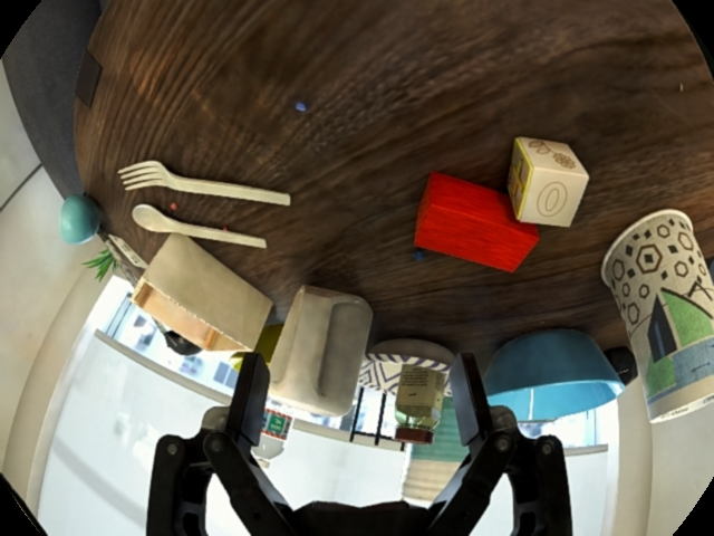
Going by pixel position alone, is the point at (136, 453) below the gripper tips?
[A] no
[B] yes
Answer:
B
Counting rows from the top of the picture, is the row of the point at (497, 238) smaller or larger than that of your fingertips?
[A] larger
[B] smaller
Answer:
B
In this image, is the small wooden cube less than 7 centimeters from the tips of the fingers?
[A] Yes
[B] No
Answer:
B
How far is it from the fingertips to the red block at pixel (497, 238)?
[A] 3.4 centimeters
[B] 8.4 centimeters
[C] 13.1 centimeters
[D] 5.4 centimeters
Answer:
B
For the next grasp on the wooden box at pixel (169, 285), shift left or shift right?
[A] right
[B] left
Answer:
B
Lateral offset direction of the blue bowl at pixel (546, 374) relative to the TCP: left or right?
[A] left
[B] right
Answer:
B
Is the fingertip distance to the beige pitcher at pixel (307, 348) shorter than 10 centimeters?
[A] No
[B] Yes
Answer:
B
